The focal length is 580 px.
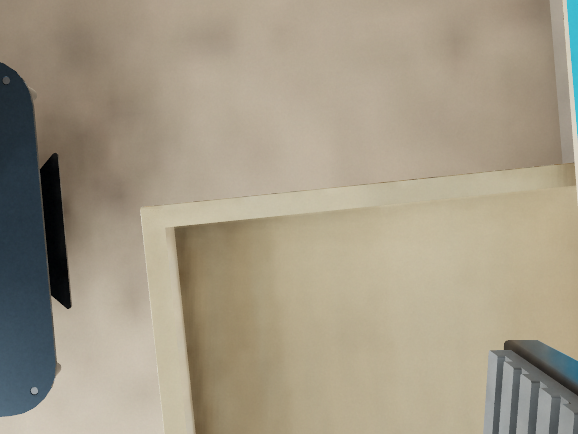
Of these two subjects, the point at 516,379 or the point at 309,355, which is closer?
the point at 516,379

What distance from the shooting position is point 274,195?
229mm

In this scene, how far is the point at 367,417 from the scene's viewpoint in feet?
0.957

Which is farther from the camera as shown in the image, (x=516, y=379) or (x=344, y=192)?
(x=344, y=192)

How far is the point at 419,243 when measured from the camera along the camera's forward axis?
293 millimetres

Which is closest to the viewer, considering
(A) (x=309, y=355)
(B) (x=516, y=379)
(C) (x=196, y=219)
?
(B) (x=516, y=379)

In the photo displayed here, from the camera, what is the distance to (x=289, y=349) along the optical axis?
0.286 metres

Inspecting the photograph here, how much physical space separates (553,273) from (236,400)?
0.165 metres

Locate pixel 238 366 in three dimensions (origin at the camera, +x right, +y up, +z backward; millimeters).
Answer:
(-25, -73, -282)

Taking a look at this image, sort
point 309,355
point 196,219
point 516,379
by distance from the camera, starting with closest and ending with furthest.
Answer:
point 516,379
point 196,219
point 309,355

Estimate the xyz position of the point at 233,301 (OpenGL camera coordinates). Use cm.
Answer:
(-2.7, -4.1, -28.1)

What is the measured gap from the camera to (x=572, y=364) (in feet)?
0.256

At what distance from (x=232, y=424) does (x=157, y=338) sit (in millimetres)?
83

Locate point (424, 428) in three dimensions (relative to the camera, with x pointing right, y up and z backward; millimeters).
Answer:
(65, -103, -296)

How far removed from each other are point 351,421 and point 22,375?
0.688 m

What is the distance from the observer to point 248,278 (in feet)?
0.925

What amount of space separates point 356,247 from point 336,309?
0.032 metres

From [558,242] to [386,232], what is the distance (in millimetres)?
83

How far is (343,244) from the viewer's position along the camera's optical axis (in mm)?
288

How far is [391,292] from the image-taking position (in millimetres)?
291

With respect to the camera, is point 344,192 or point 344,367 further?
point 344,367

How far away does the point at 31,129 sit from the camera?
0.808m

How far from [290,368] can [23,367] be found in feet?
2.217
